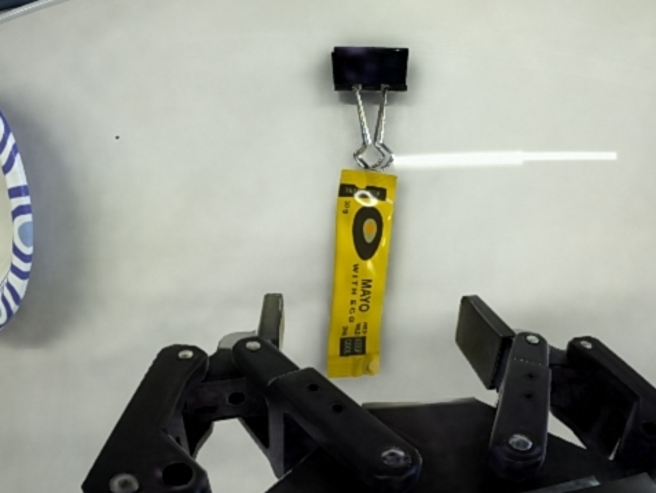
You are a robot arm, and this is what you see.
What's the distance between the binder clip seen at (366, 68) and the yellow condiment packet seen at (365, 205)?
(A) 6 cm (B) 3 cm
A
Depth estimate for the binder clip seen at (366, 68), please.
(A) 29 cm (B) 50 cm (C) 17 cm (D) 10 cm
C
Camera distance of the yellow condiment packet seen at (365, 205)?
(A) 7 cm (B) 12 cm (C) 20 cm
C
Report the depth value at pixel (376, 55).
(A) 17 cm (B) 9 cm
A
